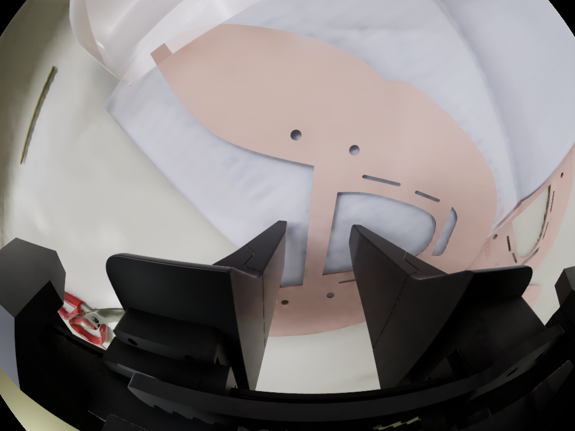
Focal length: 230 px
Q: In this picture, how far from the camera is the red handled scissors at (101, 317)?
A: ~7.0 inches
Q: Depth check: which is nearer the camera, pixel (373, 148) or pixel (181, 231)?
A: pixel (373, 148)
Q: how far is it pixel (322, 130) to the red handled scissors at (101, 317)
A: ~10.7 inches
